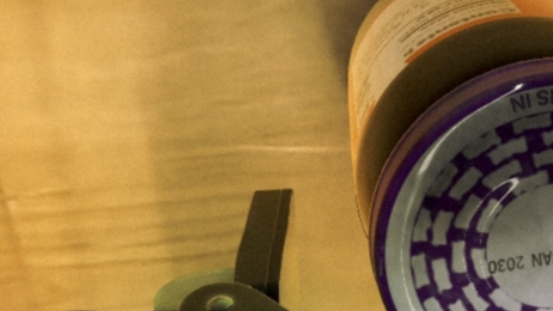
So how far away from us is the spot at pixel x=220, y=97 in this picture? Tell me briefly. Looking through the camera, the spot at pixel x=220, y=97 is about 11.1 in away.
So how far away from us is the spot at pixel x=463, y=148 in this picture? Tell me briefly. Looking through the camera, the spot at pixel x=463, y=148 is about 5.7 in away.
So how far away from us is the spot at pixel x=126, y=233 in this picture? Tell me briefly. Looking through the camera, the spot at pixel x=126, y=233 is about 11.8 in away.
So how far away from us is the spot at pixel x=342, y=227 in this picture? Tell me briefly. Looking through the camera, the spot at pixel x=342, y=227 is about 11.6 in away.
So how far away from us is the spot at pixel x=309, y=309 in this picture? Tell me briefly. Looking through the camera, the spot at pixel x=309, y=309 is about 12.0 in away.
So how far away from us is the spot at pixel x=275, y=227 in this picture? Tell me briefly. Looking through the camera, the spot at pixel x=275, y=227 is about 5.6 in away.
